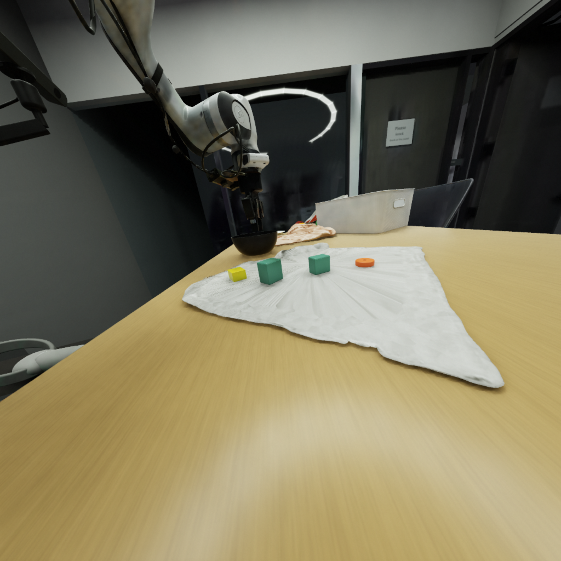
Distance (the pink cloth at x=293, y=235, the black bowl at x=240, y=241) - 351 mm
the green block at x=271, y=275 width - 45 mm
camera depth of the green block at x=271, y=275 - 311 mm
the black bowl at x=240, y=241 depth from viewpoint - 555 mm
